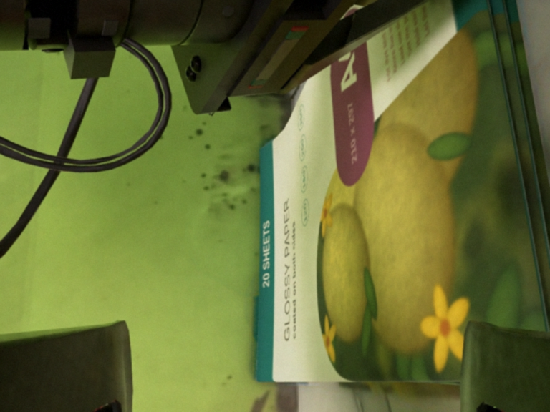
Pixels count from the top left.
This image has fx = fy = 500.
For this image, determine the depth of the spot at (398,90).
A. 22.8 cm
B. 88.3 cm
C. 44.9 cm
A
Assess if the spot at (430,99) is at a larger distance from the camera than the spot at (546,275).
A. No
B. Yes
B
Range to the spot at (346,270)?
A. 27.3 cm
B. 54.0 cm
C. 38.4 cm
D. 76.0 cm
A
I want to know how far the spot at (216,229) is from the camera.
A. 25.9 cm
B. 45.7 cm
C. 80.6 cm
D. 142.1 cm
B
